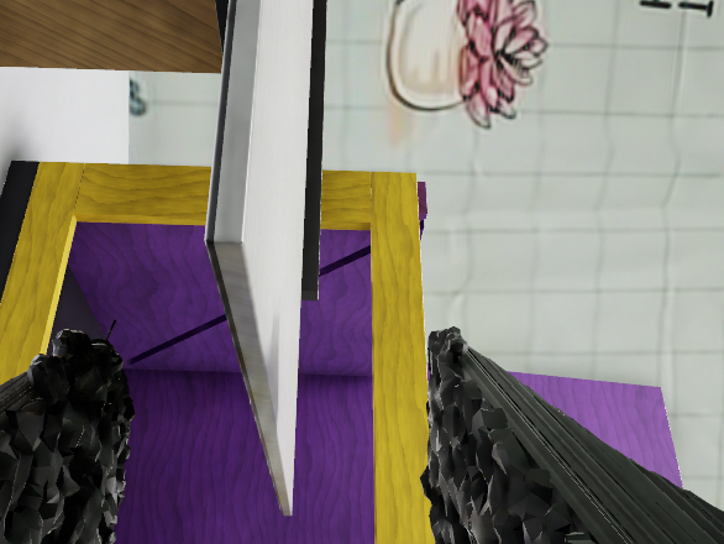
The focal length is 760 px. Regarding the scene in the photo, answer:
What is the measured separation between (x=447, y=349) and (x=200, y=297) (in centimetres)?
24.8

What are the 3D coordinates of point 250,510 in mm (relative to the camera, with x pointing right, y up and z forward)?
(-52, -110, 349)

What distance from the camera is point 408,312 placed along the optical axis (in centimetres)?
23.8

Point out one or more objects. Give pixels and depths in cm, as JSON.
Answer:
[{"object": "thin rectangular panel", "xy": [252, 119], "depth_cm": 4.7}]

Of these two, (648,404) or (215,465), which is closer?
(215,465)

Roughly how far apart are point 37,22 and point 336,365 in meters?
0.231

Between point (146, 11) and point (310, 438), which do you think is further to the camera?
point (310, 438)

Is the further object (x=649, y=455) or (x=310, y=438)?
(x=649, y=455)

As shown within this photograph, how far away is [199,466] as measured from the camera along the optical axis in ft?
1.171

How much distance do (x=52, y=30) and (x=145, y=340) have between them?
192 mm

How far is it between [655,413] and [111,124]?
331mm

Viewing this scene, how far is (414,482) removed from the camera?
211mm

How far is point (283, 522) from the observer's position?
0.347 m

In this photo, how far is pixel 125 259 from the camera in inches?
11.35

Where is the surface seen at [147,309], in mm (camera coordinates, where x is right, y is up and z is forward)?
(-93, -16, 324)

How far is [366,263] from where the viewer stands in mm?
292

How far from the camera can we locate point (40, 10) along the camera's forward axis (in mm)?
179

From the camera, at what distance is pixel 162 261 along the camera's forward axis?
0.290 meters
